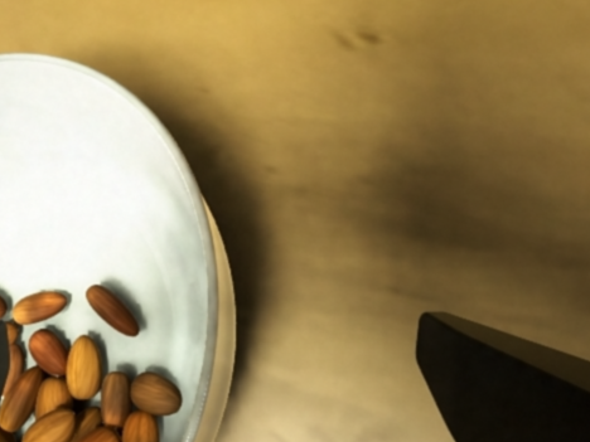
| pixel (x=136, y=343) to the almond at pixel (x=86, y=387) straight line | 0.9in |
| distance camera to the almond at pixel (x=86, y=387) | 7.3in |
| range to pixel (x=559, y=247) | 7.8in |
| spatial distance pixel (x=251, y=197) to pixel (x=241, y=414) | 3.2in |
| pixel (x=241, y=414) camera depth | 7.6in |
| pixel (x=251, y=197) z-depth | 8.5in |
